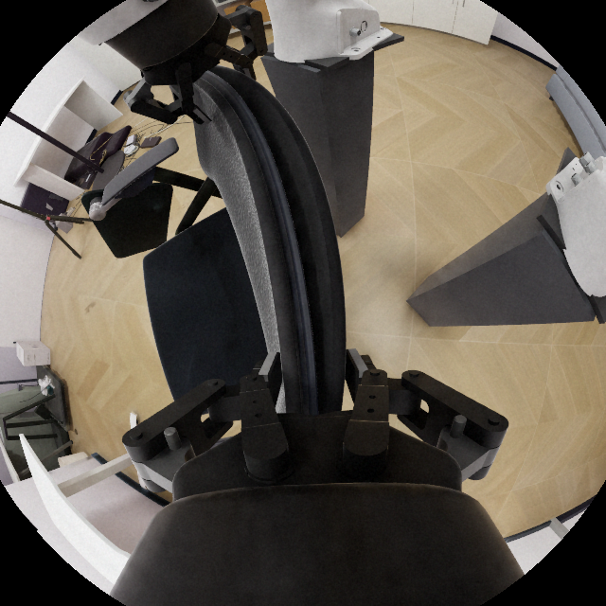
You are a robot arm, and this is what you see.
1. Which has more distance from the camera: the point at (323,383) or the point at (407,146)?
The point at (407,146).
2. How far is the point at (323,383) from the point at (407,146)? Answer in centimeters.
125cm.
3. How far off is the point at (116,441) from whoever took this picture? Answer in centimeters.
110cm.
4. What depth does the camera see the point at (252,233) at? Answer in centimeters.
25cm.
